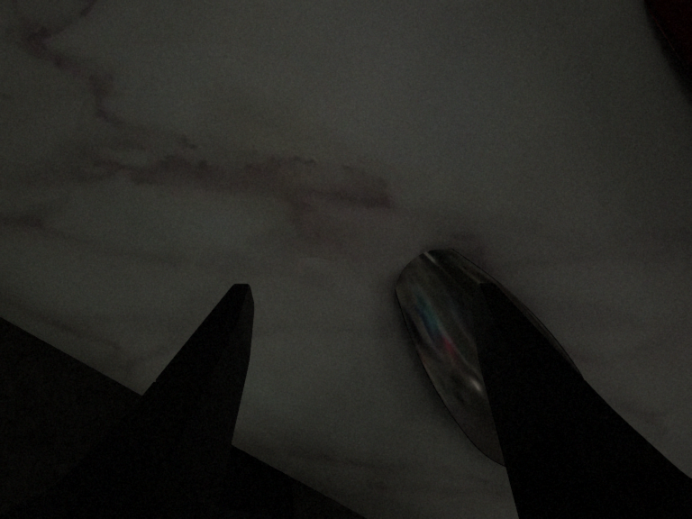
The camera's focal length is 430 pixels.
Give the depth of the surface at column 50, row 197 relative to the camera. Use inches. Depth: 13.0in.
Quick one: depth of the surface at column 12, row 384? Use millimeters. Around 1050mm.
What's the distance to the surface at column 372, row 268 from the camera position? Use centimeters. About 35.5cm from the camera.
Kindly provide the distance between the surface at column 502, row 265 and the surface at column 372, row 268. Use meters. Somewhere around 0.110m.
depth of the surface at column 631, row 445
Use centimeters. It's roughly 7.6cm from the lens.
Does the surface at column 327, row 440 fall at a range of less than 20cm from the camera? no
